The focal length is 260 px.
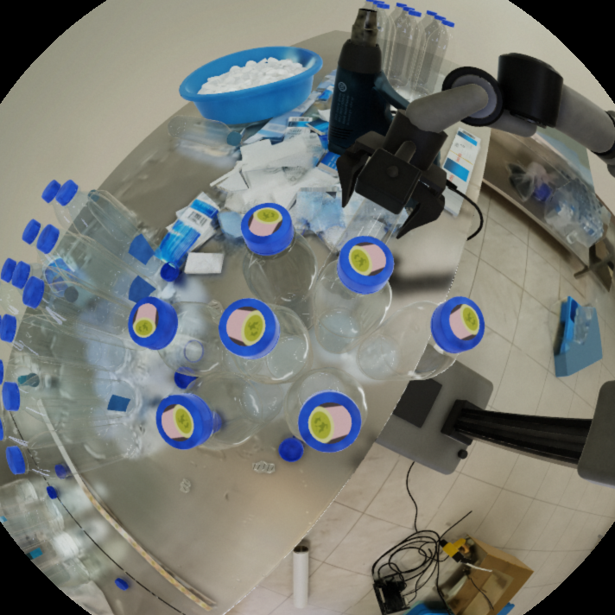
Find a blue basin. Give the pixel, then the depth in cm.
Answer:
[285,100], 40.6 cm

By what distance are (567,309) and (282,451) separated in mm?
1906

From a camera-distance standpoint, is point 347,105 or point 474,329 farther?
point 347,105

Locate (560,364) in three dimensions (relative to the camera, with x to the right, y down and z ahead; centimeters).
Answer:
(160.0, 34.6, 102.6)

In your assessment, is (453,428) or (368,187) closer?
(368,187)

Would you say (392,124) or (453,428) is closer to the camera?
(392,124)

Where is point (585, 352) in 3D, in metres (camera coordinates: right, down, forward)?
(1.876, 0.291, 0.970)

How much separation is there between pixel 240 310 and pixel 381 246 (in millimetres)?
76

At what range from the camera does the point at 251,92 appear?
346 millimetres

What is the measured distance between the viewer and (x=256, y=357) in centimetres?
11.8

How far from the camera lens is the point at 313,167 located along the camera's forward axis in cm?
37.7

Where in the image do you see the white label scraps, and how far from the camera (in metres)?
(270, 165), 0.387 metres

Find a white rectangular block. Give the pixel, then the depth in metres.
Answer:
(205, 259), 0.346 metres

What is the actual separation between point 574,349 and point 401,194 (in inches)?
73.97

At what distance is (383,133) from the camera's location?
1.056 ft

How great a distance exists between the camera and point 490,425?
59.6 centimetres

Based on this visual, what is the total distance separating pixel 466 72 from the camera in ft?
0.39

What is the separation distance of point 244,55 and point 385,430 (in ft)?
4.38

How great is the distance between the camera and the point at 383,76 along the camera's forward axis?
0.793ft

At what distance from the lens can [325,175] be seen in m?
0.37
